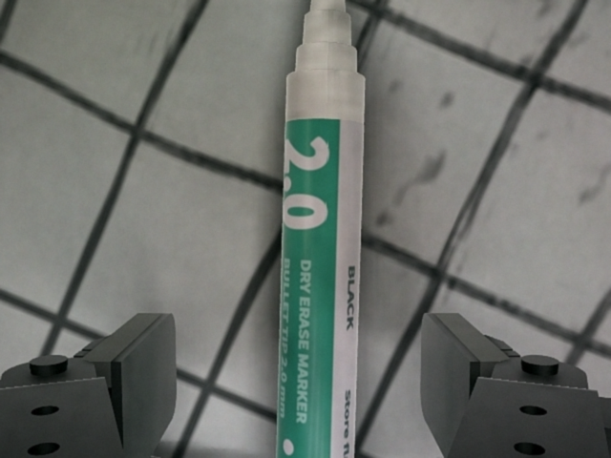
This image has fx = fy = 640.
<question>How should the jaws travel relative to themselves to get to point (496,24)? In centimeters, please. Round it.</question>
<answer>4 to the right, 7 up and 2 forward</answer>
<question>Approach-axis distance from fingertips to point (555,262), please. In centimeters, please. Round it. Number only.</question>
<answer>2</answer>
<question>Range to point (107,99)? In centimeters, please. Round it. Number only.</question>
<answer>15</answer>
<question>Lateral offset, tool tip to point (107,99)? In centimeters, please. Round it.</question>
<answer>4 to the left</answer>
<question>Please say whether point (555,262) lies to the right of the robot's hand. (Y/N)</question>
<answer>Y</answer>
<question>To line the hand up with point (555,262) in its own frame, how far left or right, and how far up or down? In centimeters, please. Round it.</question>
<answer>6 to the right and 2 up</answer>
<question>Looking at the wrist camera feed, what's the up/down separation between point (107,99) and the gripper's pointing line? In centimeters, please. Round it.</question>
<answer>6 up</answer>
